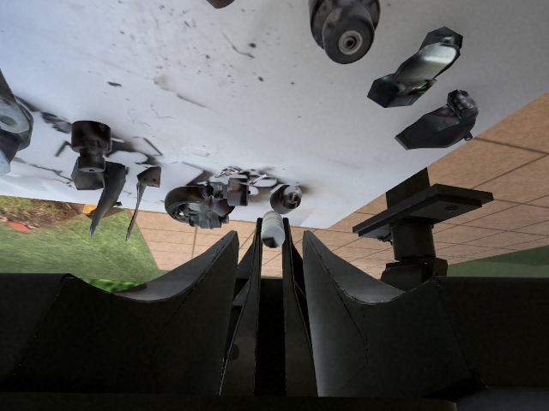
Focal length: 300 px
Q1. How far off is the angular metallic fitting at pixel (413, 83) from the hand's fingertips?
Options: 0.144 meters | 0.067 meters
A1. 0.144 meters

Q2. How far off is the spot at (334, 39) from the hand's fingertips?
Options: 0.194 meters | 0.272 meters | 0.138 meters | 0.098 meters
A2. 0.098 meters

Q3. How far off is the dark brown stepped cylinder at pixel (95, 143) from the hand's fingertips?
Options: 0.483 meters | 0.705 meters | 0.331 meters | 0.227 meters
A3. 0.227 meters

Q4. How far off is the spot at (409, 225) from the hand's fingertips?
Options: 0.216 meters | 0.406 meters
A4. 0.406 meters

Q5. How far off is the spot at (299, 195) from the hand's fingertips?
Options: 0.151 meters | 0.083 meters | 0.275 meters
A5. 0.275 meters

